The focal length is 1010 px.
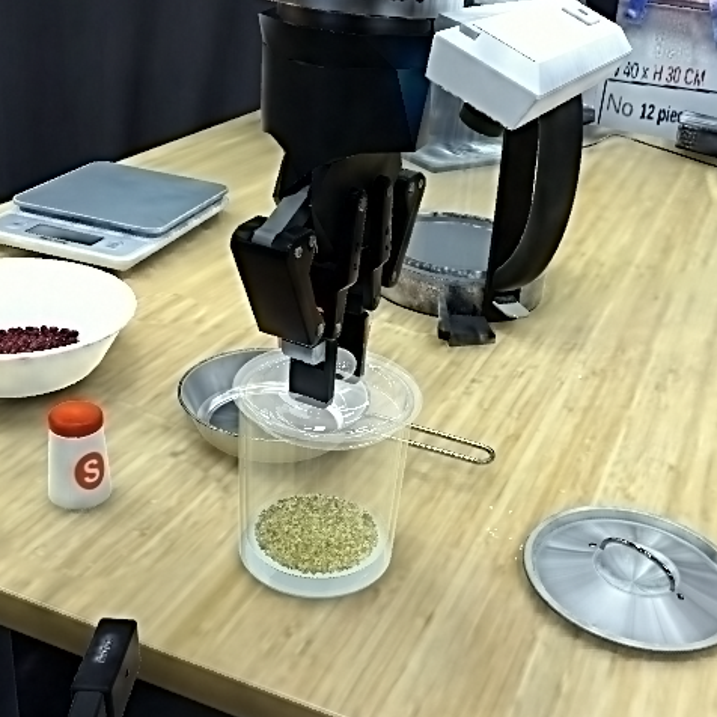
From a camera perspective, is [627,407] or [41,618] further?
[627,407]

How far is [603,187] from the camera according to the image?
3.966ft

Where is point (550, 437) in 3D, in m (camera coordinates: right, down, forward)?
(0.129, 0.053, 0.669)

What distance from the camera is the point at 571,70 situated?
1.202 feet

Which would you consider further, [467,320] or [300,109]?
[467,320]

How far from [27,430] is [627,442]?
15.15 inches

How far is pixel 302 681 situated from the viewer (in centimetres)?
45.8

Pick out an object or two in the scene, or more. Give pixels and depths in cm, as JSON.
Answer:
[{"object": "scale", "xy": [121, 223], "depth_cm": 88.1}, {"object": "clear lid", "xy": [359, 413], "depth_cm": 47.3}, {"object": "silver pan lid", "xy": [690, 592], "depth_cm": 52.3}, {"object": "small black clip", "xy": [452, 333], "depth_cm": 77.4}, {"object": "white bowl", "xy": [65, 297], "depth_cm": 73.7}]

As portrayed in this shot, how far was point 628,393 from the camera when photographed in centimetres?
73.4

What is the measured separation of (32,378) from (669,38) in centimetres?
118.0

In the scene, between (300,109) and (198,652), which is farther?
(198,652)

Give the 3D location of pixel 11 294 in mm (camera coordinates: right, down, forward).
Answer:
(-246, -45, 735)

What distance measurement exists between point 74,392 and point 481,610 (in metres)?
0.316

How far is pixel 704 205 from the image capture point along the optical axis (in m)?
1.179

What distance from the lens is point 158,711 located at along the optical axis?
139.9cm

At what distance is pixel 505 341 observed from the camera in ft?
2.618

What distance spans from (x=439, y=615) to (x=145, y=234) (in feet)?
1.637

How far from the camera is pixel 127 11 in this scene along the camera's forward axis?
1.865 m
